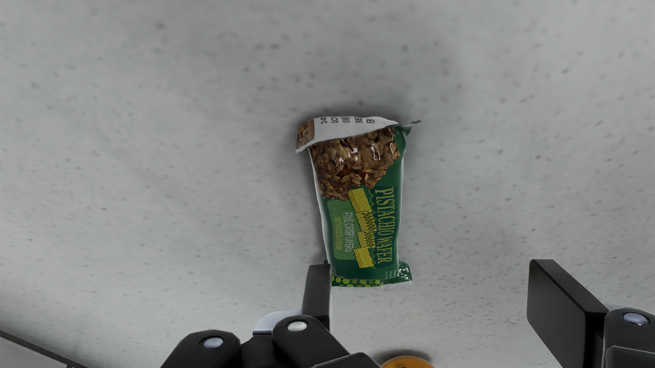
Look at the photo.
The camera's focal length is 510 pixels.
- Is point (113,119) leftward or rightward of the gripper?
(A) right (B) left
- B
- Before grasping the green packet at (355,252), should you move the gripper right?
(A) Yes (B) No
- B
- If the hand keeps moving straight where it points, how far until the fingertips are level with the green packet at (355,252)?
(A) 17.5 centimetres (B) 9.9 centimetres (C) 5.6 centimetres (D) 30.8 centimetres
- B
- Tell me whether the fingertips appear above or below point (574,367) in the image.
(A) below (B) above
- B
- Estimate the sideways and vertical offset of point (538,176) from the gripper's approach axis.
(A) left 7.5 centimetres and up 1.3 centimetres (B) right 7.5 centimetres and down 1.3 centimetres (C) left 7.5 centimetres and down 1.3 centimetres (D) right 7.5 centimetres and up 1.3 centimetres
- D
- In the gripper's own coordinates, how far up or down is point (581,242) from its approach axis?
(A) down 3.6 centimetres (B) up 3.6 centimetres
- A
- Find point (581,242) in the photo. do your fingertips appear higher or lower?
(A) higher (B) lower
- B
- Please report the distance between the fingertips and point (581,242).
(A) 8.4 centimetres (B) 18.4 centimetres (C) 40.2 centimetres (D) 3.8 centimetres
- B
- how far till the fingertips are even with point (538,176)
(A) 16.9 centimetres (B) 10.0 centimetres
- B
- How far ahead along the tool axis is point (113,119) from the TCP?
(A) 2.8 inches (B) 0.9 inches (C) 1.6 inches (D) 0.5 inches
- A
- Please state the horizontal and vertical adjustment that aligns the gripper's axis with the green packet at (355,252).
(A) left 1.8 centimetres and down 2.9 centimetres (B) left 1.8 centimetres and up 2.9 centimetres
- A
